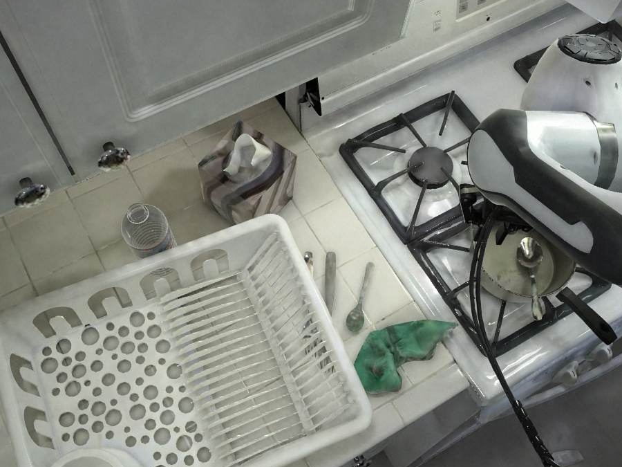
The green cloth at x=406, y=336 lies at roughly 1.006 m from the camera.
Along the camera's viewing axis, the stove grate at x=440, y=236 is 1.126 m out.
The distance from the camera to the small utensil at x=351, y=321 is 1.044 m.
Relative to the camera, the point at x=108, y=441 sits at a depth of 0.938 m.
